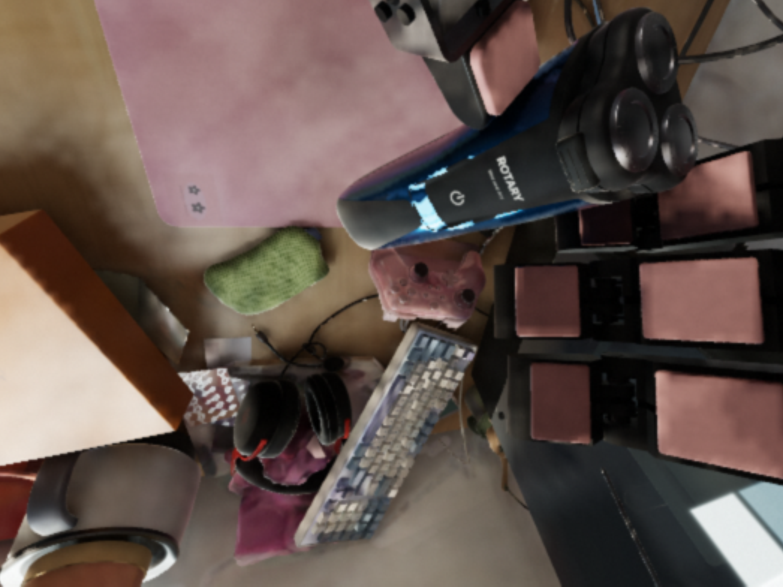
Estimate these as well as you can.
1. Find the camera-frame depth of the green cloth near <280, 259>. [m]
0.431
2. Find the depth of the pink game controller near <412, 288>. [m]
0.426
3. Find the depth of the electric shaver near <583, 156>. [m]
0.094
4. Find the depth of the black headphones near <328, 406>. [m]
0.505
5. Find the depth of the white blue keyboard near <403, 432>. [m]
0.598
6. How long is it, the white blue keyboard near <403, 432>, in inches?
15.1
